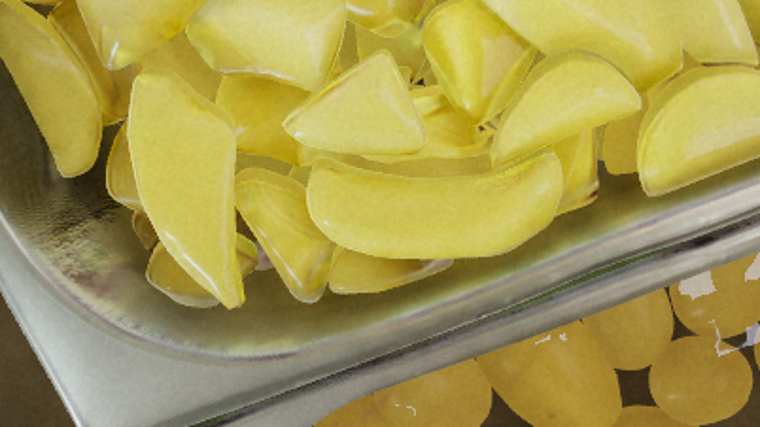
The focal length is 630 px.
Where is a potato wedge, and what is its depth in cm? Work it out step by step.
Position in the image: (420, 204)
Edge pixels: (308, 211), (559, 200)
Size in the image = √((559 - 308)² + (211 - 200)²) = 251 px
Physical size ≈ 7.3 cm
Depth = focal length · physical size / size in the image = 630 · 7.3 / 251 = 18.3 cm
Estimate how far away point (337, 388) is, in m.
0.192
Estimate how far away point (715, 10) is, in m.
0.183
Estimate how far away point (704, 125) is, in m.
0.182
